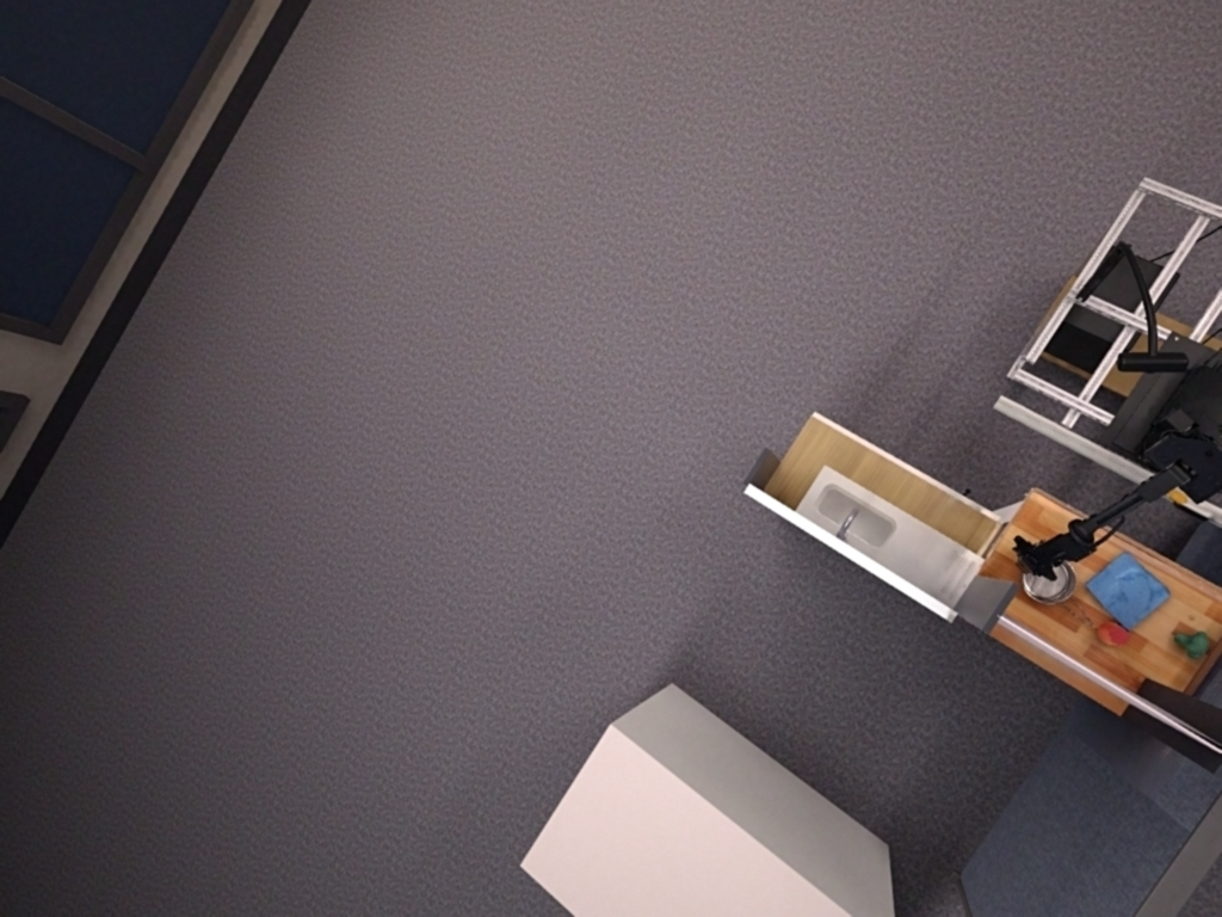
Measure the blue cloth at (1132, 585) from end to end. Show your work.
Actual span ≈ 10.5 cm
Edge pixels: (1105, 609), (1149, 571)
Span in the image = √((1149 − 1105)² + (609 − 571)²) = 58 px
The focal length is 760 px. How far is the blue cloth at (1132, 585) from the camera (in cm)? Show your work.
Distance = focal length × actual span / span in the image = 760 × 10.5 / 58 = 137.6 cm
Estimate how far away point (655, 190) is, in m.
2.523
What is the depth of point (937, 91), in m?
2.278
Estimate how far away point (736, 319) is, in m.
2.384
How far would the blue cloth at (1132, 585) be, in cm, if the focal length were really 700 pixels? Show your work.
Distance = focal length × actual span / span in the image = 700 × 10.5 / 58 = 126.7 cm
